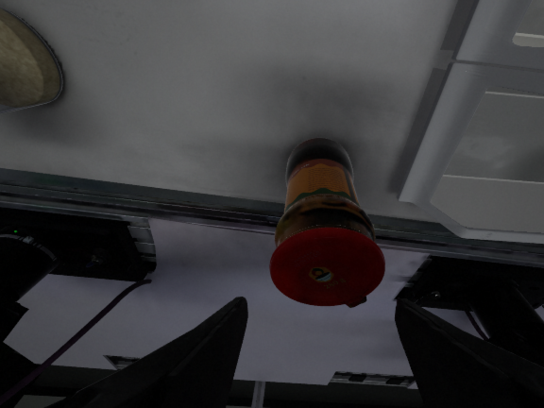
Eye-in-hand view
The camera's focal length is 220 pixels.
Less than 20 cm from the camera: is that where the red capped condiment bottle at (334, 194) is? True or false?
true
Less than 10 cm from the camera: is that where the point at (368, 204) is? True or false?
false
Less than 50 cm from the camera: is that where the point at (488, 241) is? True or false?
true
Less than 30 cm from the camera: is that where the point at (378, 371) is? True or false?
false
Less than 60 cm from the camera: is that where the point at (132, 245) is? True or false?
true
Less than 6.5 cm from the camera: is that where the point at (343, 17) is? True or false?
false
